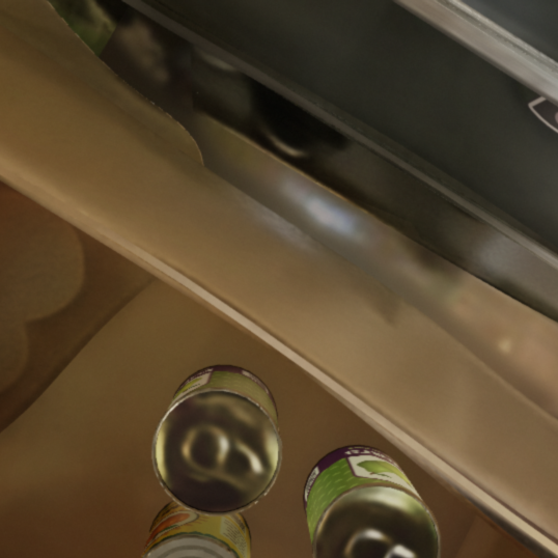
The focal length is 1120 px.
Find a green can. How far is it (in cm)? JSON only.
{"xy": [224, 408], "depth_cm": 49.0}
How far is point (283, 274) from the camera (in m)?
0.431
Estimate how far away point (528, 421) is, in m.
0.446
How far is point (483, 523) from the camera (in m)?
0.580
